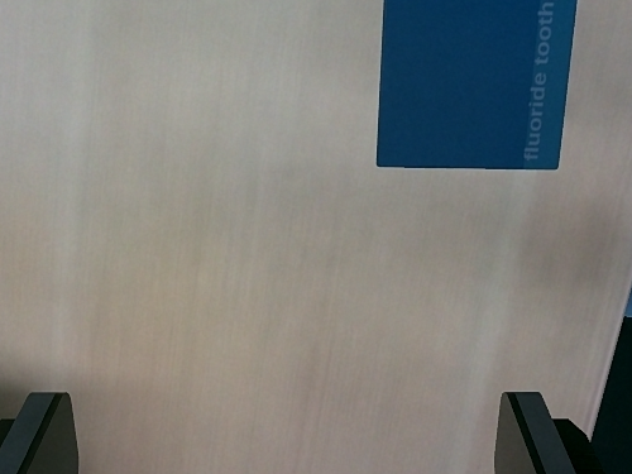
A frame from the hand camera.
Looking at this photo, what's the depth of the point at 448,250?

366mm

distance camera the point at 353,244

365mm

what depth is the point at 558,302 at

373mm

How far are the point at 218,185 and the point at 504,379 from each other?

156mm

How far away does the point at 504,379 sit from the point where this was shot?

384mm

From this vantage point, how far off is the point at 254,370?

382mm

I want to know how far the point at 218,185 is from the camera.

357mm

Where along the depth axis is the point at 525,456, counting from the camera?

148mm

